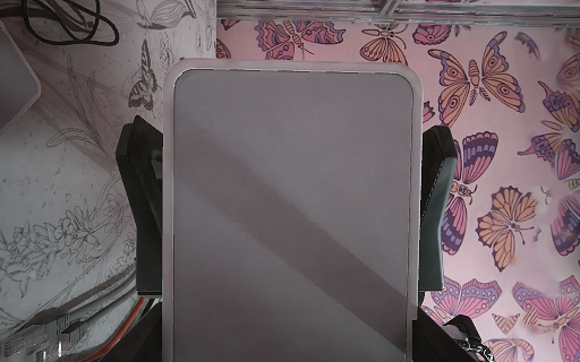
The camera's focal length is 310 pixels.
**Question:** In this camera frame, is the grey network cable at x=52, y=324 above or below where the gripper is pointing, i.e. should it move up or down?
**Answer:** down

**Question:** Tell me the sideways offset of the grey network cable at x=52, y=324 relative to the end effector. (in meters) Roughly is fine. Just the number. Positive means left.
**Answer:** 0.15

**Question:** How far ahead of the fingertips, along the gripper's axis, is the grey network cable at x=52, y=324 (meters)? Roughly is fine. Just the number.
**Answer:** 0.07

